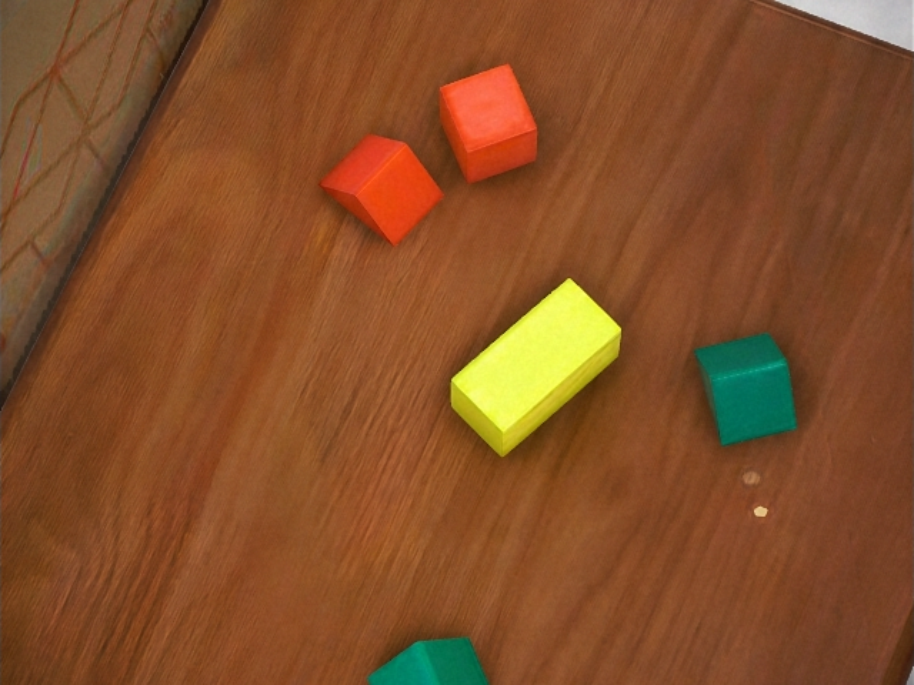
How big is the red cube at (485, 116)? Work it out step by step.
Real span ≈ 4.0 cm
Edges: (469, 77), (507, 170)
Span in pixels = √((507 − 469)² + (170 − 77)²) = 100 px
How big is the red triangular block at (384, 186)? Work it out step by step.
Real span ≈ 3.9 cm
Edges: (349, 152), (419, 221)
Span in pixels = √((419 − 349)² + (221 − 152)²) = 98 px
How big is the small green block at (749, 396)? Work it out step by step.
Real span ≈ 3.9 cm
Edges: (736, 339), (759, 437)
Span in pixels = √((759 − 736)² + (437 − 339)²) = 101 px
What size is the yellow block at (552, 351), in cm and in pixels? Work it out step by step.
Real span ≈ 6.5 cm
Edges: (469, 425), (601, 309)
Span in pixels = √((601 − 469)² + (425 − 309)²) = 176 px
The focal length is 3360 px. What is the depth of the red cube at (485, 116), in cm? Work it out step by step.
Distance = focal length × real span / span in pixels = 3360 × 4.0 / 100 = 134.4 cm
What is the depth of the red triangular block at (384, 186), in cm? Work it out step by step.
Distance = focal length × real span / span in pixels = 3360 × 3.9 / 98 = 133.7 cm
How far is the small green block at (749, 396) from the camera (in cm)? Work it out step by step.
Distance = focal length × real span / span in pixels = 3360 × 3.9 / 101 = 129.7 cm
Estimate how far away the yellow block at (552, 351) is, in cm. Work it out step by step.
Distance = focal length × real span / span in pixels = 3360 × 6.5 / 176 = 124.1 cm
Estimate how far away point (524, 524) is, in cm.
123.8
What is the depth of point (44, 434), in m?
1.25
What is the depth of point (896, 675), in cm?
121.9
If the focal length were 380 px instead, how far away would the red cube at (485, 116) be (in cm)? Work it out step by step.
Distance = focal length × real span / span in pixels = 380 × 4.0 / 100 = 15.2 cm
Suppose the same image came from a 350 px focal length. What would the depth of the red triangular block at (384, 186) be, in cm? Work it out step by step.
Distance = focal length × real span / span in pixels = 350 × 3.9 / 98 = 13.9 cm
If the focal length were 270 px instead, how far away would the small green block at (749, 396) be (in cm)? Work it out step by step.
Distance = focal length × real span / span in pixels = 270 × 3.9 / 101 = 10.4 cm
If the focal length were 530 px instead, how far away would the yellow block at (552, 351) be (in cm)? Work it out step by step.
Distance = focal length × real span / span in pixels = 530 × 6.5 / 176 = 19.6 cm
